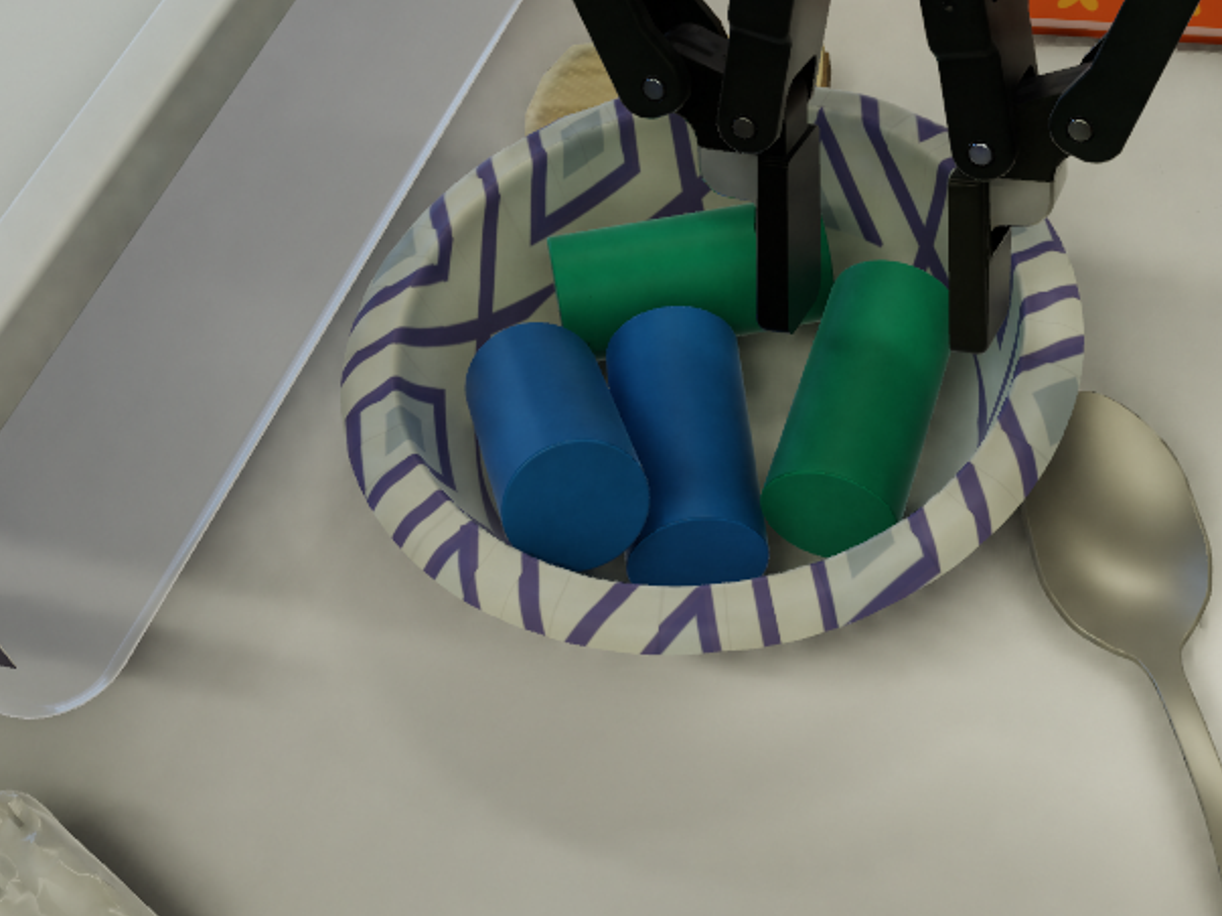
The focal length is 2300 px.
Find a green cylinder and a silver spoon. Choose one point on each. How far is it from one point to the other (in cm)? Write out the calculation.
Green cylinder: pixel (831, 491), depth ≈ 44.9 cm
Silver spoon: pixel (1121, 540), depth ≈ 47.1 cm
Gap across the image ≈ 5.9 cm
Depth gap = 47.1 - 44.9 = 2.2 cm
Total distance = √(gap across the image² + depth gap²) = √(5.9² + 2.2²) = 6.3 cm
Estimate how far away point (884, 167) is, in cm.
50.5
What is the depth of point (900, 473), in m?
0.455
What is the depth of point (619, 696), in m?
0.456
